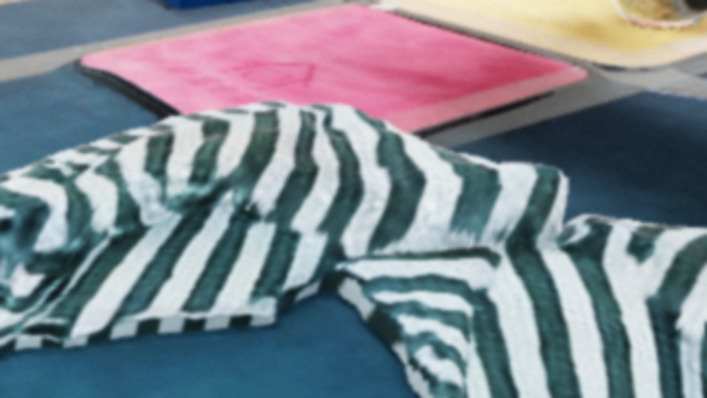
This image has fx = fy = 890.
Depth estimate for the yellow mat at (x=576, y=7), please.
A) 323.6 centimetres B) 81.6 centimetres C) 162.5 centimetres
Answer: B)
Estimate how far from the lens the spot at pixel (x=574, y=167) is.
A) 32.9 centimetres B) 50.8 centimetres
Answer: B)
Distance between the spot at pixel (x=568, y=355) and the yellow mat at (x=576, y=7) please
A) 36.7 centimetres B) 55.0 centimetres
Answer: B)
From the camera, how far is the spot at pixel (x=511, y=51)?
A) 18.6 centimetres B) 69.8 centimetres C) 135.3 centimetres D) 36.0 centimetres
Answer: B)
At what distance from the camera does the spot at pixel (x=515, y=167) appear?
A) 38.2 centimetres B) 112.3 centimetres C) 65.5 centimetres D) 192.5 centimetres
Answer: A)
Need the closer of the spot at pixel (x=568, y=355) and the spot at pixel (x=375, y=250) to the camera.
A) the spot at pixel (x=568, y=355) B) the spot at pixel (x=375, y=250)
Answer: A)
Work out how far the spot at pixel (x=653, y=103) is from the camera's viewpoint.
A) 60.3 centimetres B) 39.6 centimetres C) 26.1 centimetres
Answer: A)
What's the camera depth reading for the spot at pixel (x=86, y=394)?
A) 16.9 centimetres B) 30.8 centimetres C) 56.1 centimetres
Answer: B)
